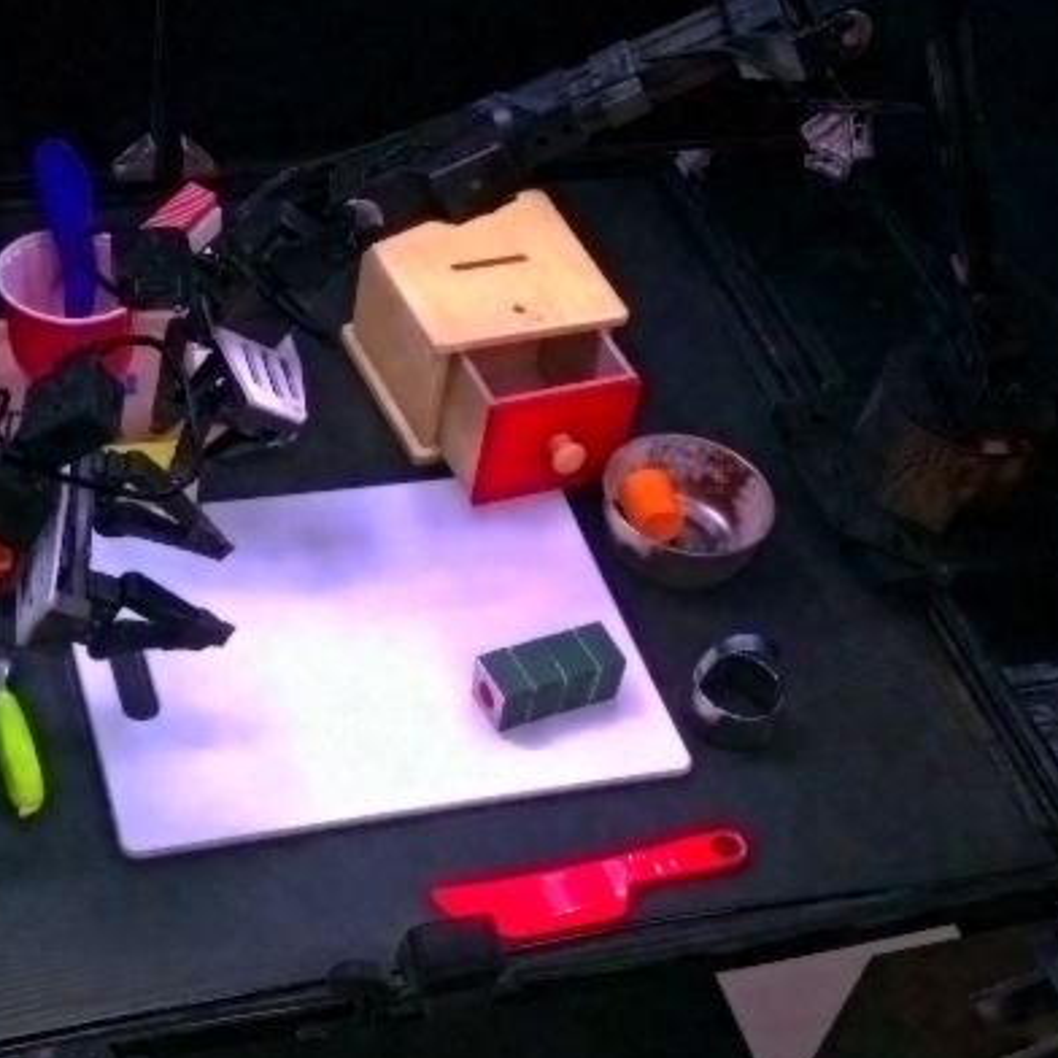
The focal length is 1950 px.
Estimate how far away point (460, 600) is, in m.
1.295
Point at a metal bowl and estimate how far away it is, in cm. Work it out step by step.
Pixel: (743, 492)
Edge pixels: (601, 511), (773, 511)
Size in pixels = 773 - 601 = 172 px
Physical size ≈ 12.1 cm
Depth = focal length × physical size / size in pixels = 1950 × 12.1 / 172 = 137.2 cm
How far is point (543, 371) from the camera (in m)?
1.444
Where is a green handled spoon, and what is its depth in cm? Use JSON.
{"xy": [25, 762], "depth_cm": 113.7}
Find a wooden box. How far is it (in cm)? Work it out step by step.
Pixel: (514, 330)
Edge pixels: (386, 419), (612, 289)
Size in pixels = √((612 - 386)² + (419 - 289)²) = 261 px
Physical size ≈ 18.5 cm
Depth = focal length × physical size / size in pixels = 1950 × 18.5 / 261 = 138.2 cm
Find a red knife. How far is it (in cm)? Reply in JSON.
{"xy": [522, 913], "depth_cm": 114.2}
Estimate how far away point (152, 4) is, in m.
1.427
